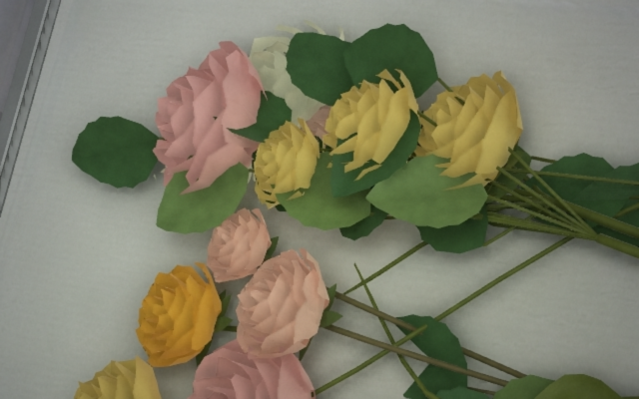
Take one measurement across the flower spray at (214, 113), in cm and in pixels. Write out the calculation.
Real span ≈ 6.4 cm
Endpoints: (156, 142), (263, 90)
Span in the image = √((263 − 156)² + (142 − 90)²) = 119 px
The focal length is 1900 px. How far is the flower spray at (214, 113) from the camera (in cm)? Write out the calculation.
Distance from the camera = focal length × real span ÷ span in the image = 1900 × 6.4 ÷ 119 = 102.2 cm
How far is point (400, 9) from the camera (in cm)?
102.6
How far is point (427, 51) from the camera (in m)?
0.96
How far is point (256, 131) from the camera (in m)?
0.99
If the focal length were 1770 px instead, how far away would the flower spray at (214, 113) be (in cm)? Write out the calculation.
Distance from the camera = focal length × real span ÷ span in the image = 1770 × 6.4 ÷ 119 = 95.2 cm
